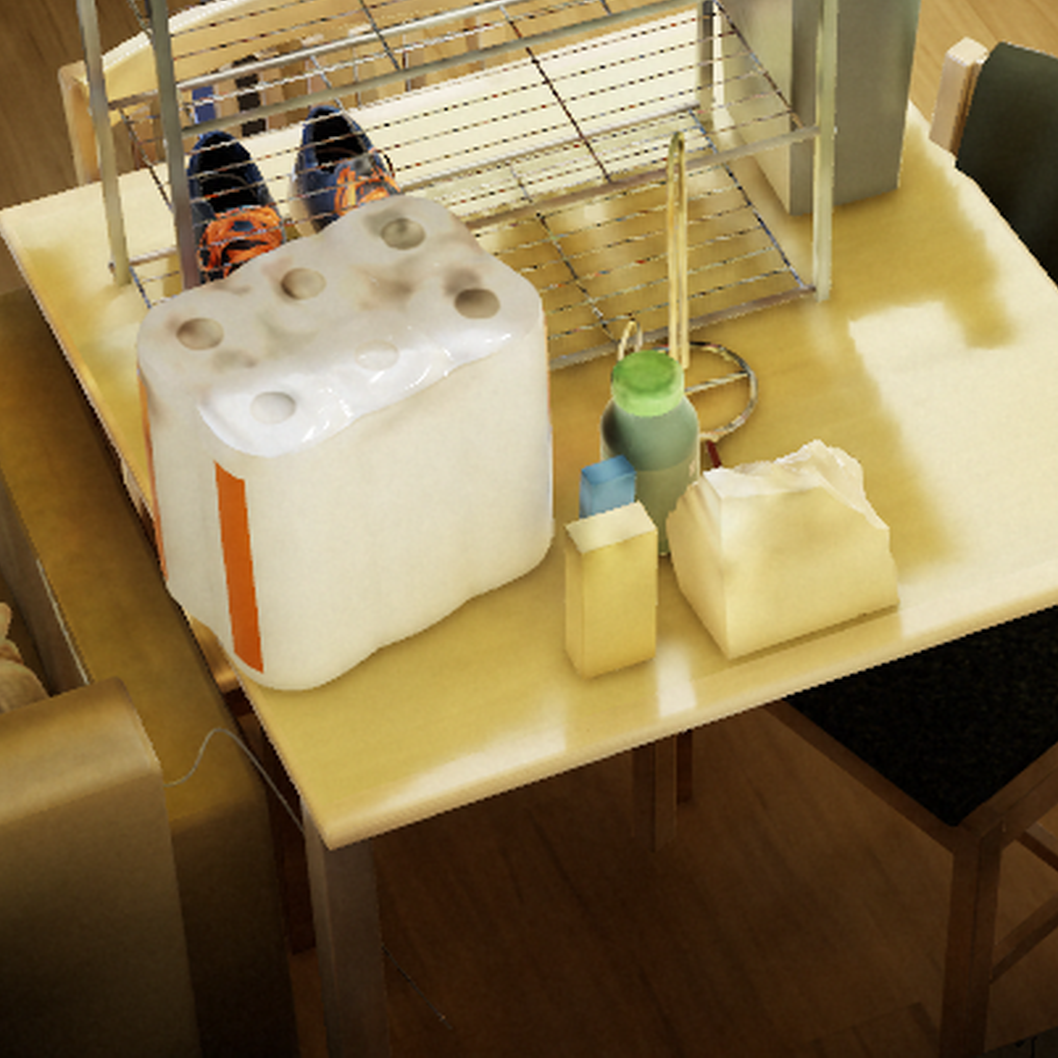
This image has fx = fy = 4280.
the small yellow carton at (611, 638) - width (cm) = 8
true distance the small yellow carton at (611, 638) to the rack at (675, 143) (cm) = 44
